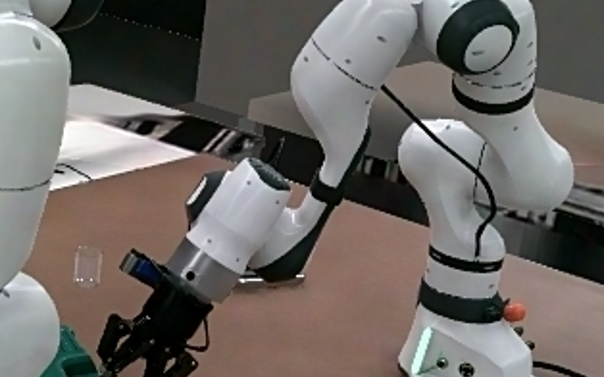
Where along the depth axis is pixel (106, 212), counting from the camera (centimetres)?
249.4
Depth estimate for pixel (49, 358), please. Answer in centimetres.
105.8
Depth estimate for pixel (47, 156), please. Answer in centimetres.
89.7
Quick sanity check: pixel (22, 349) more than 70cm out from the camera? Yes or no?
yes
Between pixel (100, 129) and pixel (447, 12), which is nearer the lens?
pixel (447, 12)
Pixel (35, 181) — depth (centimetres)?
89.8
